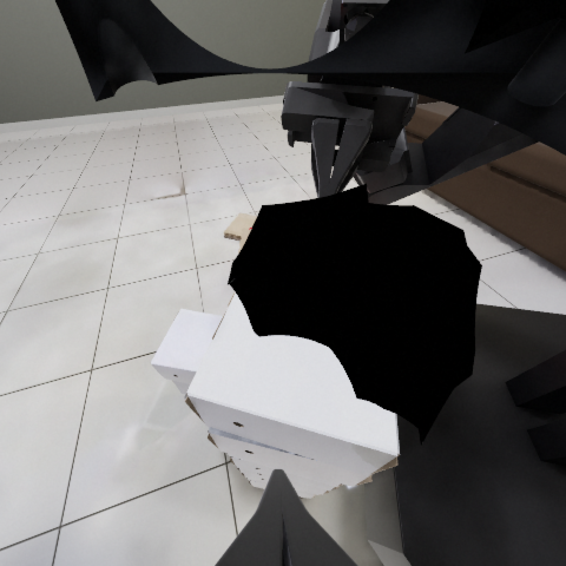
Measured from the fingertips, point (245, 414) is seven centimetres away.
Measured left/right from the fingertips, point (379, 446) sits six centimetres to the right.
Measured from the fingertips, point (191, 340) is thirty-six centimetres away.
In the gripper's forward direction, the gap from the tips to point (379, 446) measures four centimetres.
